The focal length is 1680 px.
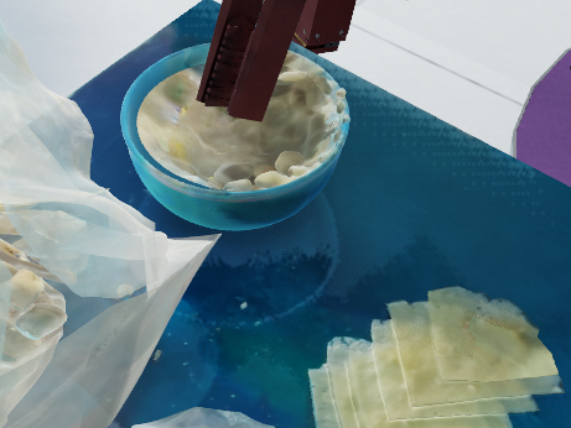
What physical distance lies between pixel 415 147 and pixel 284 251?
0.364 feet

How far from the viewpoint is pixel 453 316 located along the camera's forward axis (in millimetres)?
852

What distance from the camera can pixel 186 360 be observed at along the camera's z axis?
0.829 m

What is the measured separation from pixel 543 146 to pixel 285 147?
73.6cm

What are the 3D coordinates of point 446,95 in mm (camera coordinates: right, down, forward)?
(205, -151, 2134)

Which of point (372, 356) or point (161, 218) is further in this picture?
point (161, 218)

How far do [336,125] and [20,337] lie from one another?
25.4 centimetres

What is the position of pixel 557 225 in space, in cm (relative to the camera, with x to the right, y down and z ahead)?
(14.7, 0.6, 90.2)

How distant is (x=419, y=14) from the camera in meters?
2.252

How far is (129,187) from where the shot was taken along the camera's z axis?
3.002 feet

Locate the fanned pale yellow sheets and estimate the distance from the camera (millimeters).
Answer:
(465,330), 845 millimeters

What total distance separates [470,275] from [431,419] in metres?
0.101

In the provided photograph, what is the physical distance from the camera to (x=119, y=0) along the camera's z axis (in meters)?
2.256

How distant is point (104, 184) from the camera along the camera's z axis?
91.6 cm

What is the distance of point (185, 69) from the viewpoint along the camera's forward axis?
2.997 ft

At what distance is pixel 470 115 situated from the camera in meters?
2.109

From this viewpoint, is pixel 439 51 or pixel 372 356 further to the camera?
pixel 439 51
